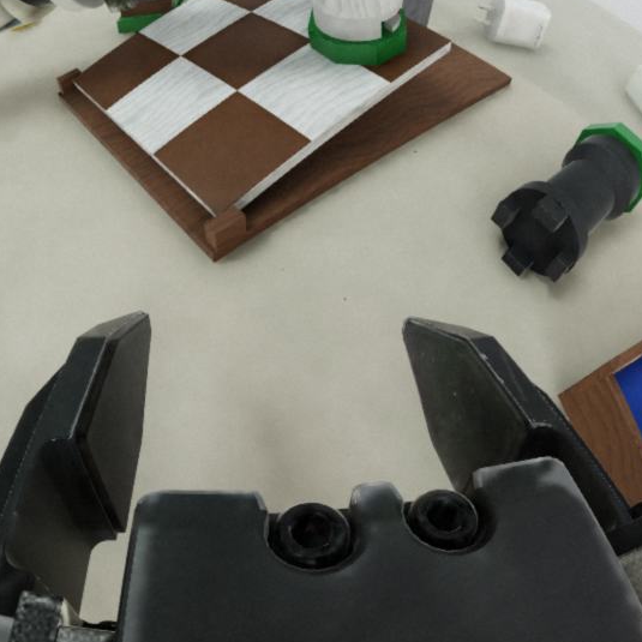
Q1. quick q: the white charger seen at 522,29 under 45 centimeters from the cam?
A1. yep

